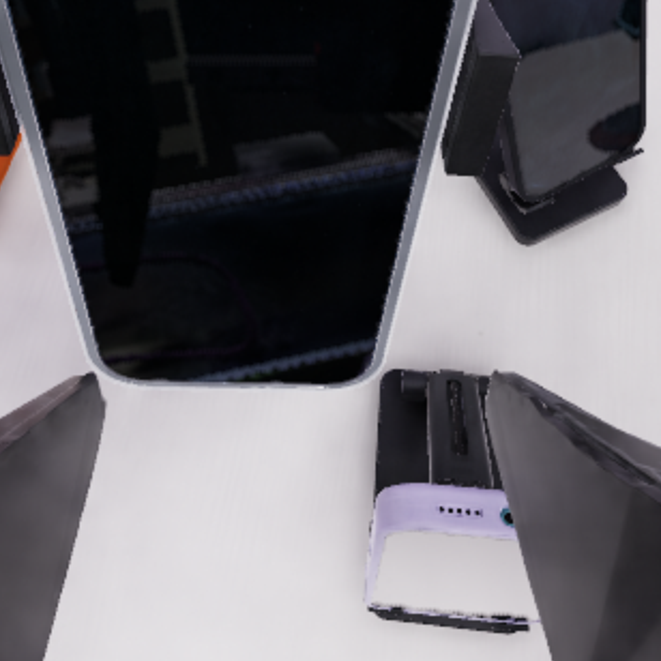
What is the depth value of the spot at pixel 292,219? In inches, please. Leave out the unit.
5.3

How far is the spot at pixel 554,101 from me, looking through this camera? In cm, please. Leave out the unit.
30.0

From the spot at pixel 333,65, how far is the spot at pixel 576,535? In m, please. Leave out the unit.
0.085

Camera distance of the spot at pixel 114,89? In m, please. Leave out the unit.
0.107

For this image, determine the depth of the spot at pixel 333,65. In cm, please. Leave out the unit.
10.6

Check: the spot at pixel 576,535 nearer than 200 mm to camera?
yes

